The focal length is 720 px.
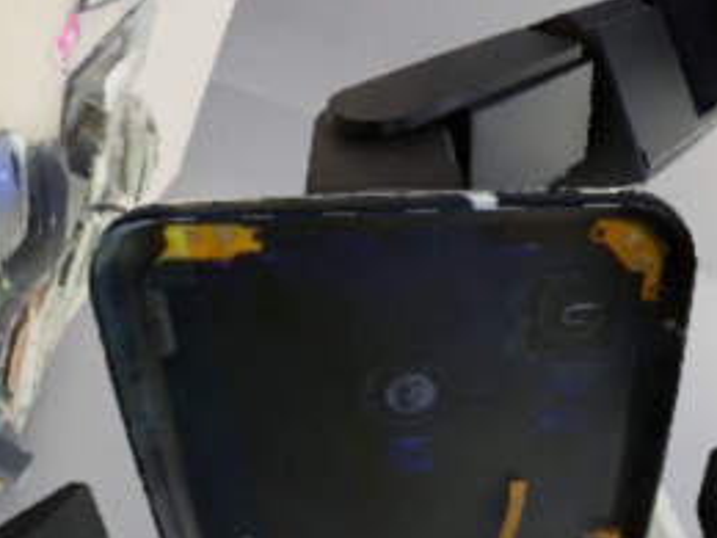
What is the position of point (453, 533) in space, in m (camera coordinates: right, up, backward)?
(0.015, -0.041, -0.107)

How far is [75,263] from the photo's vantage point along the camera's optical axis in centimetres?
43.0

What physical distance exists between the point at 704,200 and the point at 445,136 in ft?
5.29

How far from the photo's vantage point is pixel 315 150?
11.23 inches

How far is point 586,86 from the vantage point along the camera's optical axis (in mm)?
357

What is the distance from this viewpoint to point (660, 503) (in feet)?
1.75

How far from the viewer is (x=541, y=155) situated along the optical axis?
0.35 m

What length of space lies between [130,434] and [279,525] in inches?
1.13

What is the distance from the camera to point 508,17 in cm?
148.7

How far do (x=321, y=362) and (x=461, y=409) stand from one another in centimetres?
2.0

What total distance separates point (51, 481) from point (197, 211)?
462 mm

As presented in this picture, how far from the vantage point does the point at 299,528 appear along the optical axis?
107 mm

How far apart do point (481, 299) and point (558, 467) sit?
3.1 cm

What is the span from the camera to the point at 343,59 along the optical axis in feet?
5.03

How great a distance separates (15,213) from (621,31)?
32.6 cm

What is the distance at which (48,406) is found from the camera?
52.7 cm

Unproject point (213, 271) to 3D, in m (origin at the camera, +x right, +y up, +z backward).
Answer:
(-0.018, 0.000, -0.088)

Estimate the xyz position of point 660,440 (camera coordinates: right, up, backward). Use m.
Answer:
(0.042, -0.024, -0.093)
